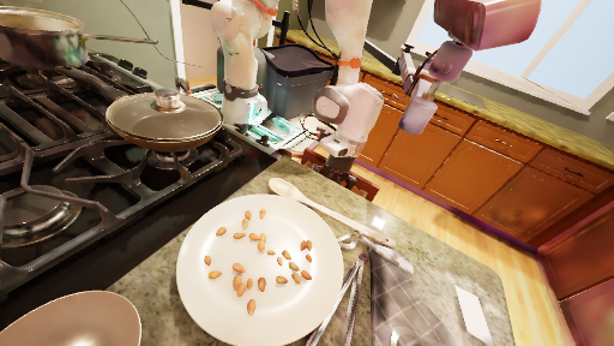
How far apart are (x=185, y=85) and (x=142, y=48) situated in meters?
0.536

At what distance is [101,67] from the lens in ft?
2.149

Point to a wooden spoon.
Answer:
[284,191]

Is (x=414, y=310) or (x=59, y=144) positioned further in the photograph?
(x=59, y=144)

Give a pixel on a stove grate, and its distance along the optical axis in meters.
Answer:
[41,141], 0.419 meters

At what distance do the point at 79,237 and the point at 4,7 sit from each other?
26.46 inches

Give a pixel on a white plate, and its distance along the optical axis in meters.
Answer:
(220, 310), 0.301 meters

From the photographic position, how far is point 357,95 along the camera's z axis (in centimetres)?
55.5

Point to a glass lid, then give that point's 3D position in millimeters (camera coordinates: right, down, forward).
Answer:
(193,114), at (-223, -115, 450)

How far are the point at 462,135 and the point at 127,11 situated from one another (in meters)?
2.192

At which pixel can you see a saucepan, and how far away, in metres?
(24, 35), 0.489 metres

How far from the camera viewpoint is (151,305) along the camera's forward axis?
0.297 metres

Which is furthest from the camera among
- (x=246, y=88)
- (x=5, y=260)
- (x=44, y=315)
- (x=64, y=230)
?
(x=246, y=88)

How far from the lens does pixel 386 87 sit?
1846 mm

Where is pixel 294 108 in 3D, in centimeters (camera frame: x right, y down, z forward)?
(-5.9, -30.0, 106.6)

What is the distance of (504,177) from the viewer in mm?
1747

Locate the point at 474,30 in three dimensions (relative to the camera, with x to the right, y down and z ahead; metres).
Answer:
(0.124, -0.105, 0.169)

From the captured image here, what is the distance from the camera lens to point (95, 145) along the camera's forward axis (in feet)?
1.349

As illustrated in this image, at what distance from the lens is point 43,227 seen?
12.72 inches

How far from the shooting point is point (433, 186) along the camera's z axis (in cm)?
204.7

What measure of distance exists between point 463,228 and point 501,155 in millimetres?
712
